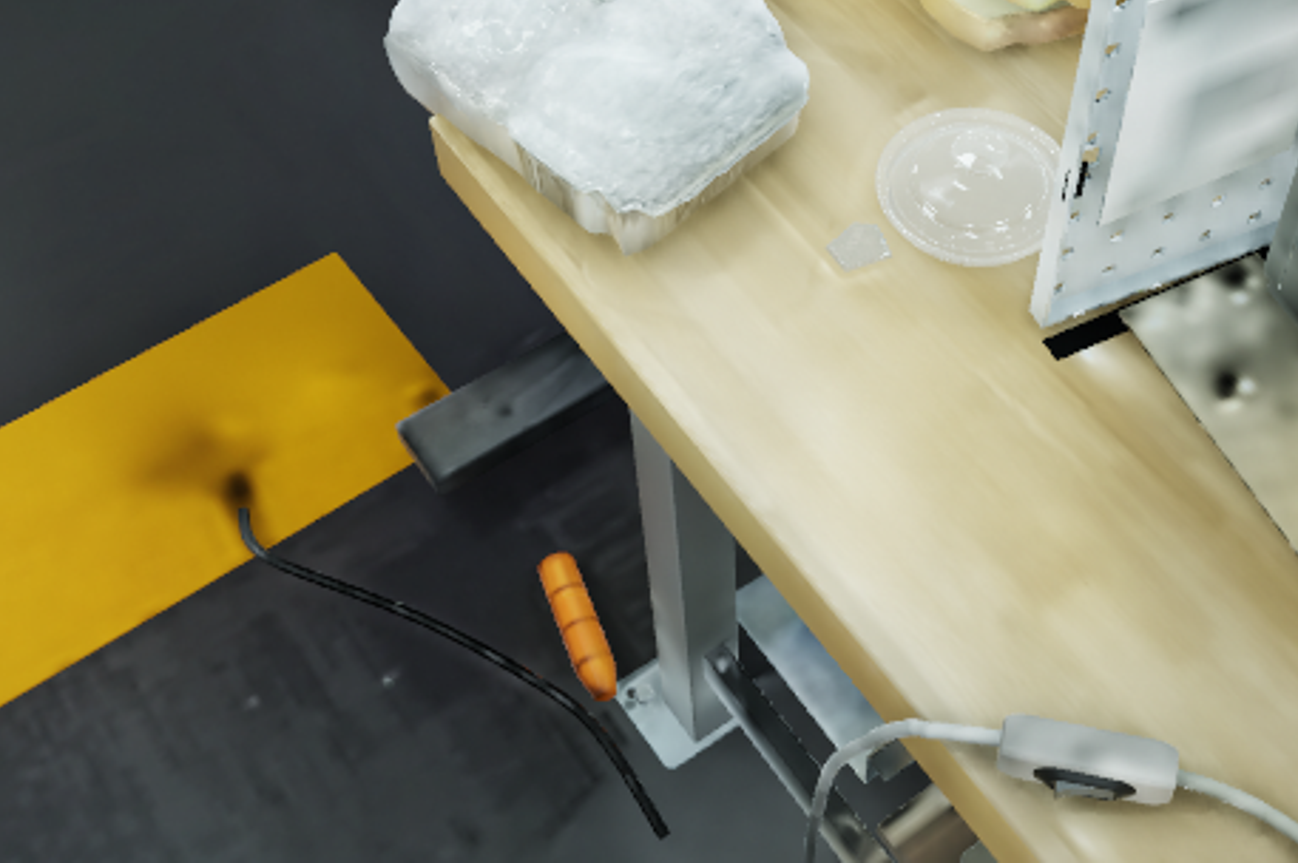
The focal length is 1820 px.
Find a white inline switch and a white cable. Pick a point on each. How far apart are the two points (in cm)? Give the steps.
White inline switch: at (1052, 759), depth ≈ 66.1 cm
White cable: at (1200, 782), depth ≈ 66.7 cm
Gap in the image plane ≈ 5.6 cm
Depth gap = 66.7 − 66.1 = 0.6 cm
Distance = √(gap in the image plane² + depth gap²) = √(5.6² + 0.6²) = 5.6 cm
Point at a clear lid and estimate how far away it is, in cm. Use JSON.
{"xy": [935, 191], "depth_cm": 83.0}
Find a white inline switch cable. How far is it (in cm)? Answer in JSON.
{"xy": [967, 730], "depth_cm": 67.7}
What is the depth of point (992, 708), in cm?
69.6
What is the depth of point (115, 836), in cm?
139.7
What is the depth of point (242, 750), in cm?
144.2
